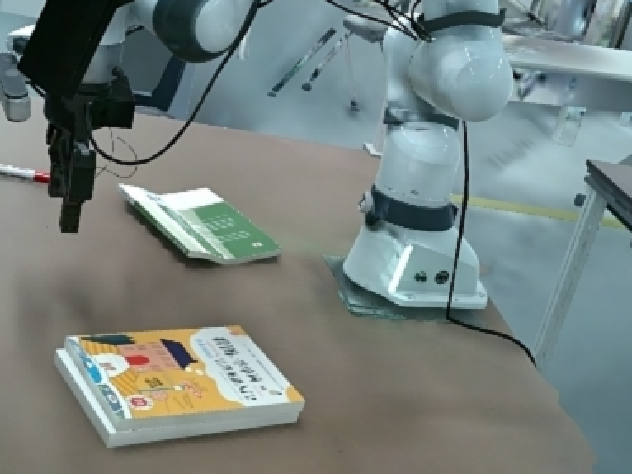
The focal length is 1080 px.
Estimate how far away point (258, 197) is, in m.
1.89
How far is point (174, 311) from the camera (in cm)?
144.2
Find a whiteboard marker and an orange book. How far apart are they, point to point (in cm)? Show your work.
Whiteboard marker: at (22, 172), depth ≈ 172.4 cm
Orange book: at (164, 370), depth ≈ 123.5 cm
Gap in the image plane ≈ 39.3 cm
Depth gap = 172.4 − 123.5 = 48.9 cm
Distance = √(gap in the image plane² + depth gap²) = √(39.3² + 48.9²) = 62.7 cm
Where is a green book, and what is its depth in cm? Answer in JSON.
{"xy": [210, 233], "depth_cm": 167.5}
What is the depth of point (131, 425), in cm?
113.7
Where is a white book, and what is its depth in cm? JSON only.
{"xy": [129, 436], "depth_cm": 114.2}
